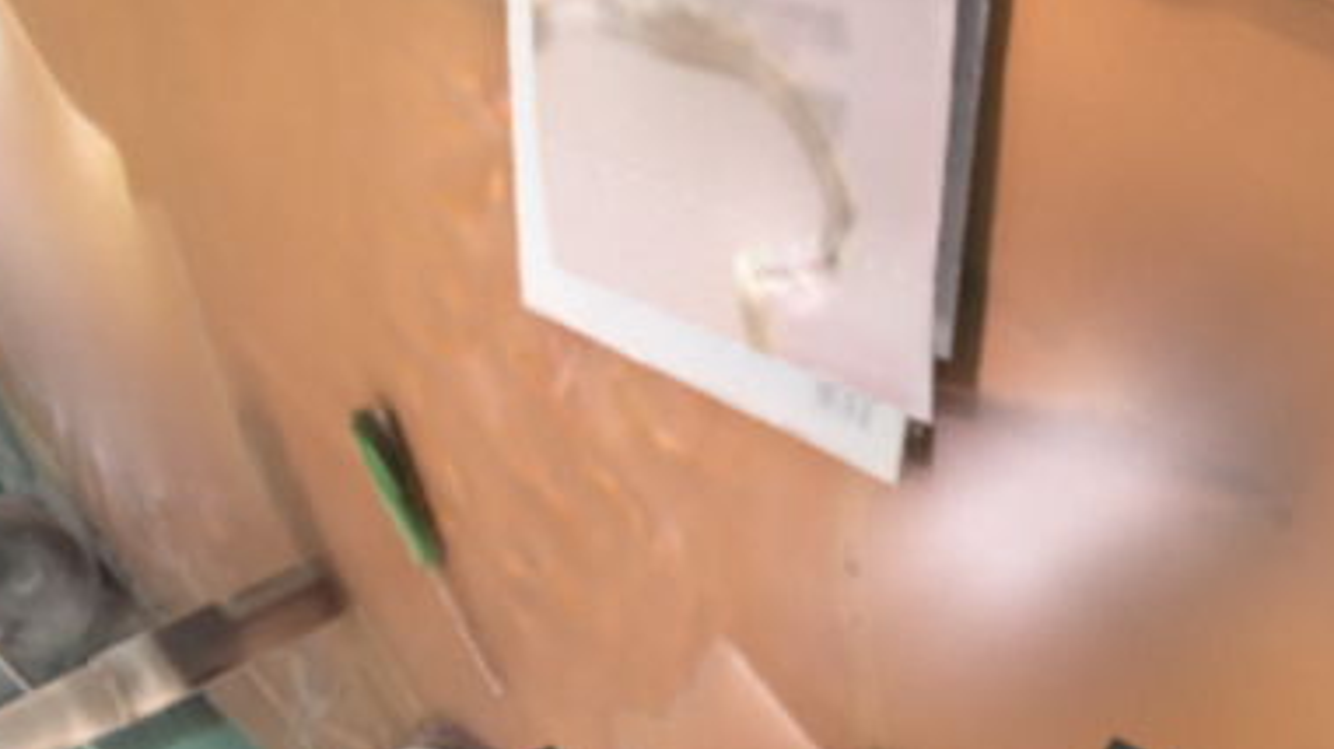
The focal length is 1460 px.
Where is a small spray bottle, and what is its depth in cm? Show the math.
Pixel: (138, 687)
Opposite edges: (112, 691), (335, 579)
Apparent size = √((335 − 112)² + (691 − 579)²) = 250 px
Physical size ≈ 6.9 cm
Depth = focal length × physical size ÷ apparent size = 1460 × 6.9 ÷ 250 = 40.3 cm
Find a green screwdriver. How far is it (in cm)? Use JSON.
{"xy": [390, 484], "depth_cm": 38.6}
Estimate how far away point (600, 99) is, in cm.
26.9
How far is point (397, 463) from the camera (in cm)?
38.7
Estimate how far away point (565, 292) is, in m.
0.305
